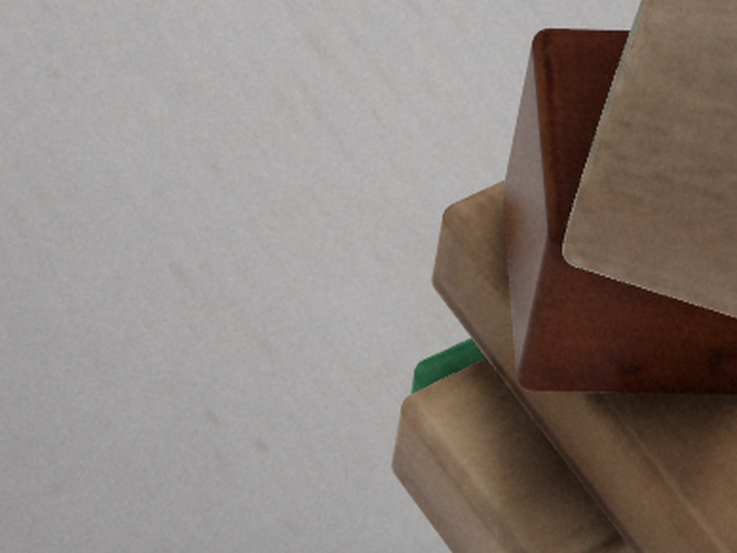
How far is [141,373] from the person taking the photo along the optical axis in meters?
0.586

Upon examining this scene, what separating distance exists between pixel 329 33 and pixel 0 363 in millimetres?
83

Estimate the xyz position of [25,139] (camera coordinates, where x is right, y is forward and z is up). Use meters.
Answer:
(-0.053, 0.609, 0.021)

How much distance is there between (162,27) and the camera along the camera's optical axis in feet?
2.049

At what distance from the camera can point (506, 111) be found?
2.039ft

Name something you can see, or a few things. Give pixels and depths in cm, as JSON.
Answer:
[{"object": "curved tan wood block", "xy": [734, 75], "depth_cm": 41.3}]

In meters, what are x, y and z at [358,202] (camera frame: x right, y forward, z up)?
(-0.002, 0.608, 0.012)

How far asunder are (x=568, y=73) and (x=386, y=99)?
179 mm

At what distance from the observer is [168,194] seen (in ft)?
1.987

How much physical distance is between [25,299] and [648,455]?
0.538 feet

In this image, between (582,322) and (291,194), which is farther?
(291,194)

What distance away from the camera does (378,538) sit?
1.883ft

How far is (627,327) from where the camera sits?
1.458 feet

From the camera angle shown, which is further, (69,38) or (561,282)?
(69,38)

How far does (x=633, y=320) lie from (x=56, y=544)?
0.492 feet

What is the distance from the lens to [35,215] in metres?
0.601

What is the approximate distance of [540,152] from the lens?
43.9cm

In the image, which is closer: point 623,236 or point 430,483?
point 623,236
